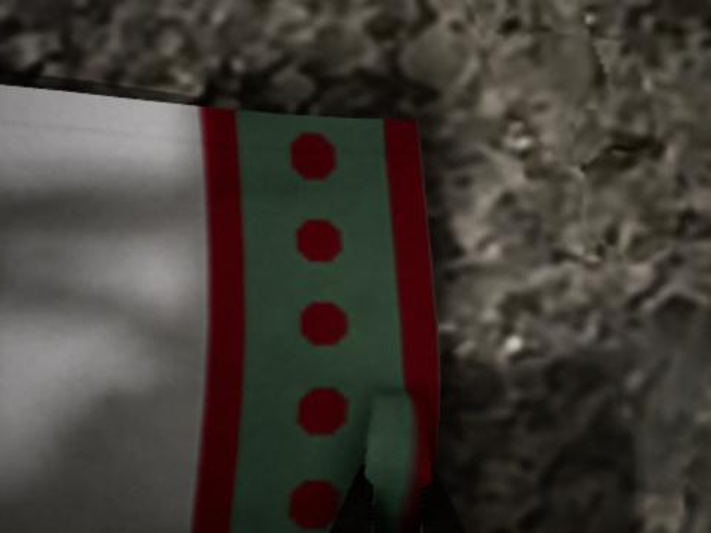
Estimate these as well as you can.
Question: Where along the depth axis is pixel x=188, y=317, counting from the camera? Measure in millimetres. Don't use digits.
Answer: one hundred fifty-six millimetres

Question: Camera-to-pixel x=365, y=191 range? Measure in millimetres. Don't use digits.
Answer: one hundred sixty-two millimetres

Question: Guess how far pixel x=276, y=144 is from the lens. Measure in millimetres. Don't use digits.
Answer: one hundred sixty-one millimetres

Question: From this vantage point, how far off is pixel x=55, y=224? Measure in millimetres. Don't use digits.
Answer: one hundred fifty-seven millimetres

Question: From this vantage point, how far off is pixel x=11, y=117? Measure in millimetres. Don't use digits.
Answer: one hundred fifty-seven millimetres

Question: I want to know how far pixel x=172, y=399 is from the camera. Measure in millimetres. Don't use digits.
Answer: one hundred fifty-four millimetres

